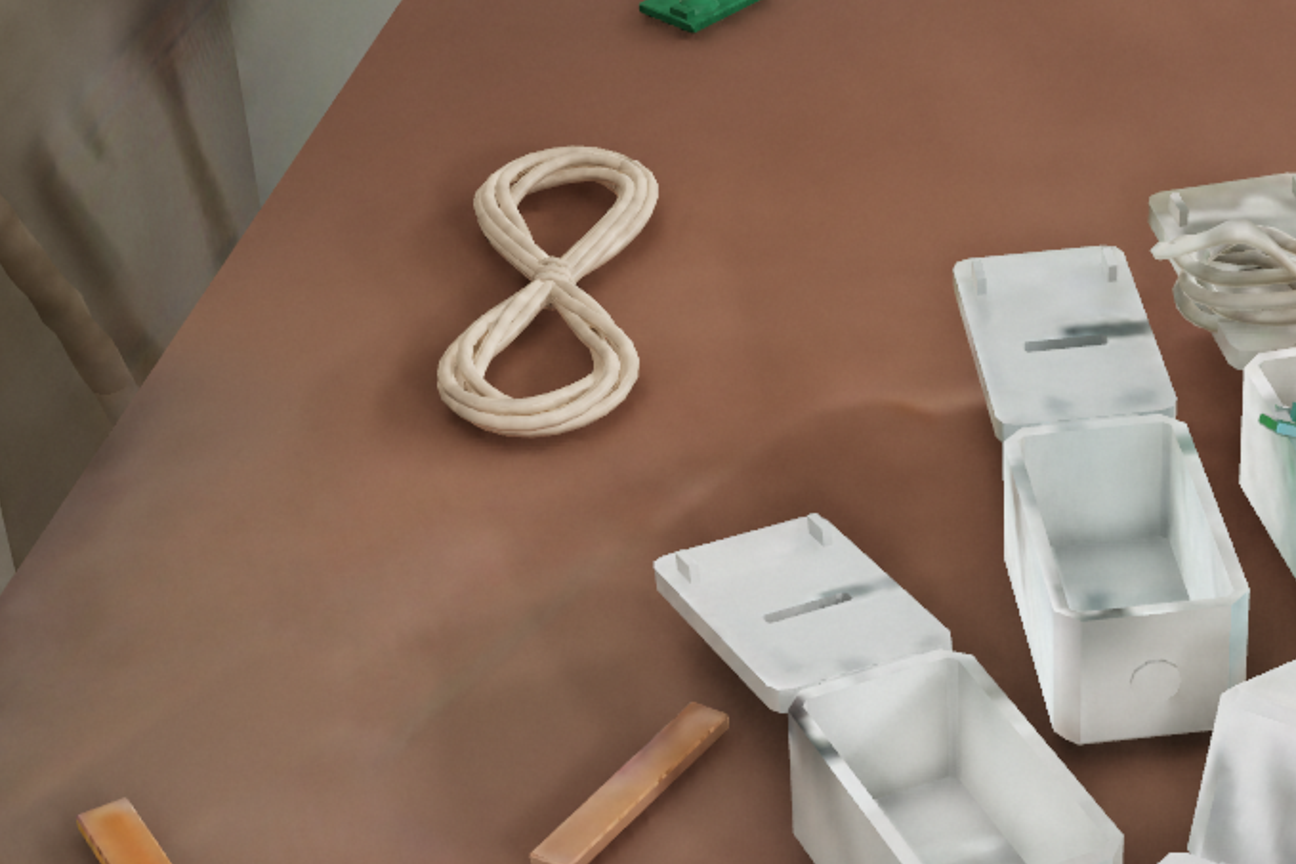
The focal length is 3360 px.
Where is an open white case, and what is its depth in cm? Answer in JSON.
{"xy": [1111, 586], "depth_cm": 27.4}
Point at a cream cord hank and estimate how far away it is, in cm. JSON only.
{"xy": [625, 176], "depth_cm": 32.9}
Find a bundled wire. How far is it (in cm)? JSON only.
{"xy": [1193, 262], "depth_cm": 28.3}
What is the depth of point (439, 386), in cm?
30.3
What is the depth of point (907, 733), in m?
0.25
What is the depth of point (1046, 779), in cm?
23.9
